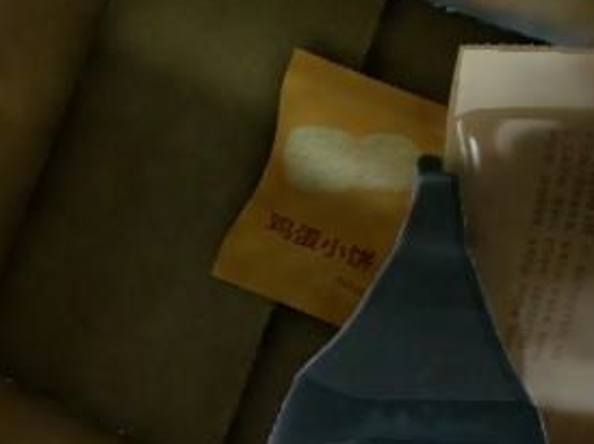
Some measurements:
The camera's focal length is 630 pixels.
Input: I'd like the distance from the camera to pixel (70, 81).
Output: Depth: 197 mm.
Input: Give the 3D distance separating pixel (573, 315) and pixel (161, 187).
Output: The distance is about 125 mm.
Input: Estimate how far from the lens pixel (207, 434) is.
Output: It's about 203 mm away.
